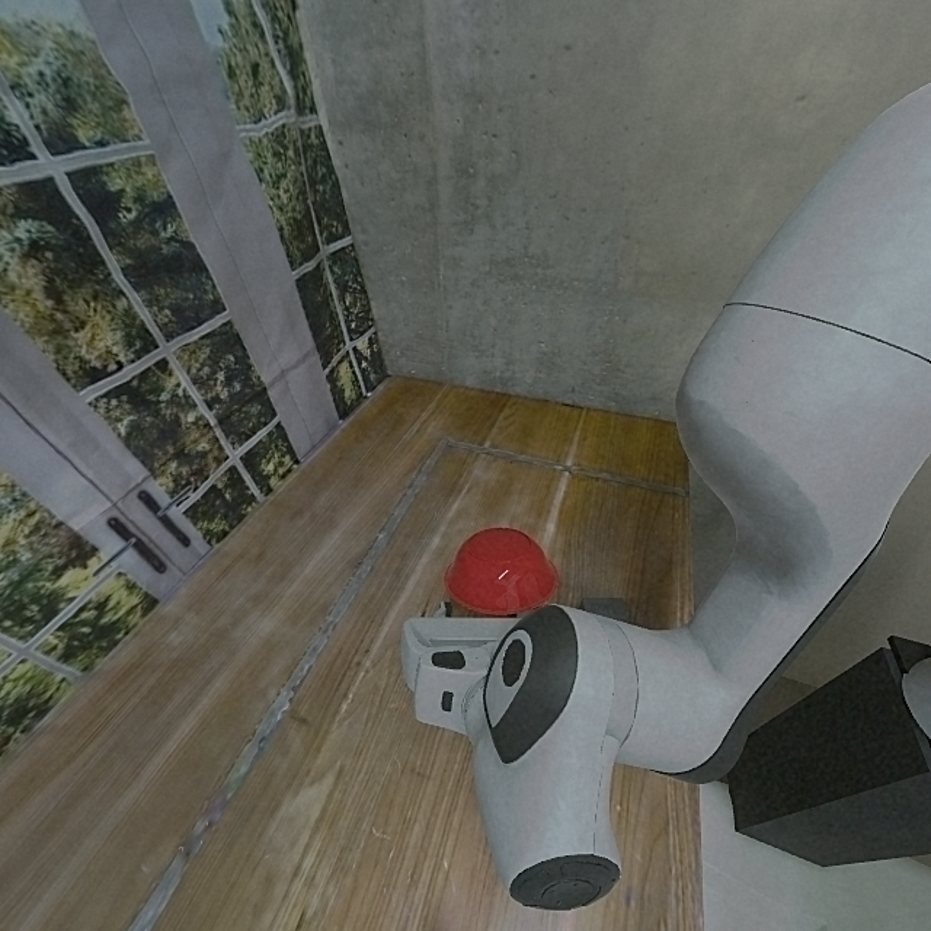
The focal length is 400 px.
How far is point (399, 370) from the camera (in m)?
1.082
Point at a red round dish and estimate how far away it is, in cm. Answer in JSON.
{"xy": [501, 586], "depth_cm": 51.0}
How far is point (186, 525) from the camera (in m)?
0.621
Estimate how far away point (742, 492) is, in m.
0.205
